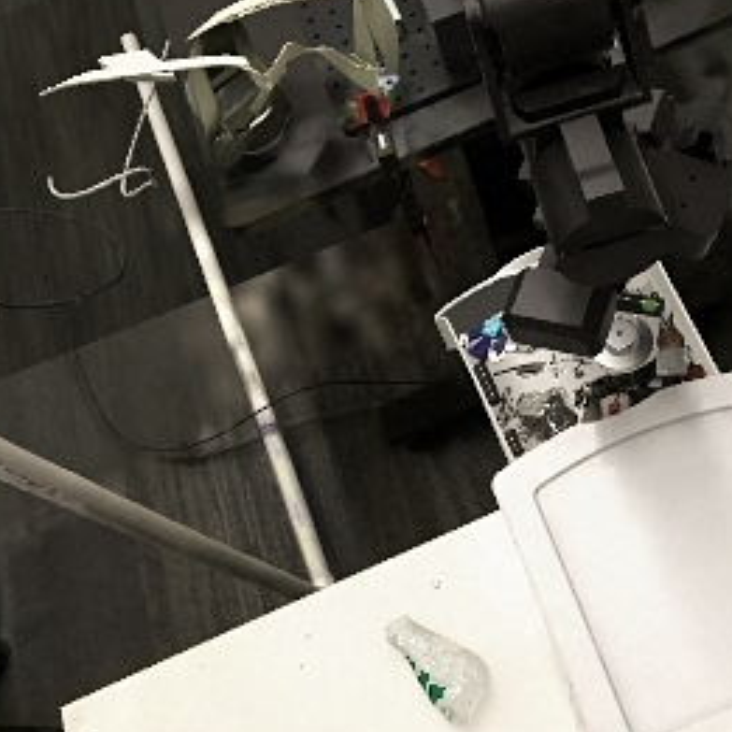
Input: Hey, which is nearer the camera, the point at (506,248) or the point at (1,124)?
Output: point at (506,248)
Input: Does the camera see the point at (419,88) from a shorter distance than the point at (270,323)?
Output: yes
Input: Range to the point at (422,141)? (Unit: m) Round it. Just the number.
Output: 1.0
Input: Depth comparison between the point at (413,65) and the point at (7,248): which is farther?
Output: point at (7,248)
Input: How much is the distance from the point at (413,65) to the point at (506,248)? (Unit: m) Round it. Just the number.
Output: 0.4
